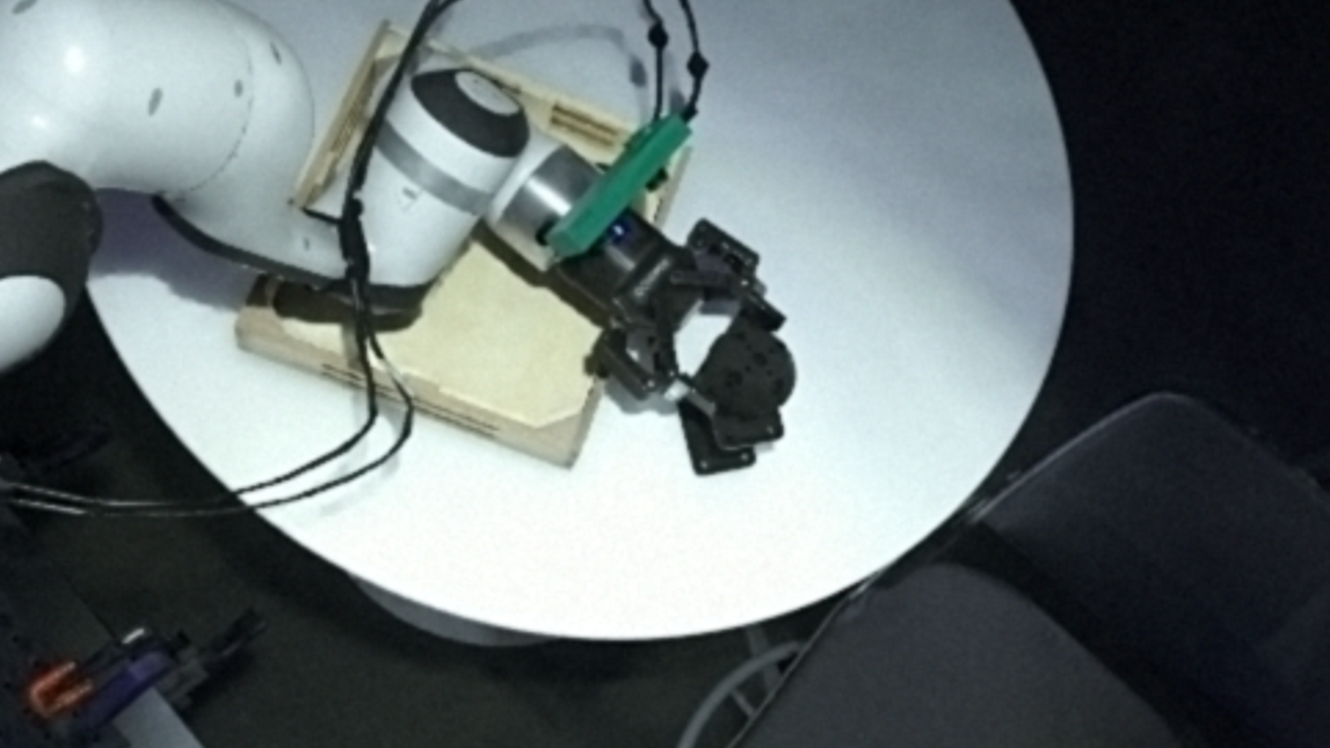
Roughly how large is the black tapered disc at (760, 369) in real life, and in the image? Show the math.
Actual span: about 7.0 cm
Endpoints: (707, 369), (796, 369)
Apparent span = 796 - 707 = 89 px
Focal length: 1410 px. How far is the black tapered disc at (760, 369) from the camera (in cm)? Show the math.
Depth = focal length * actual span / apparent span = 1410 * 7.0 / 89 = 110.9 cm
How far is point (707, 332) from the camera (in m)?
1.247
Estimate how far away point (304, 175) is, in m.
1.177
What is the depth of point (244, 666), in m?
2.043
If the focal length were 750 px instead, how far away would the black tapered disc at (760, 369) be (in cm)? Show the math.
Depth = focal length * actual span / apparent span = 750 * 7.0 / 89 = 59.0 cm
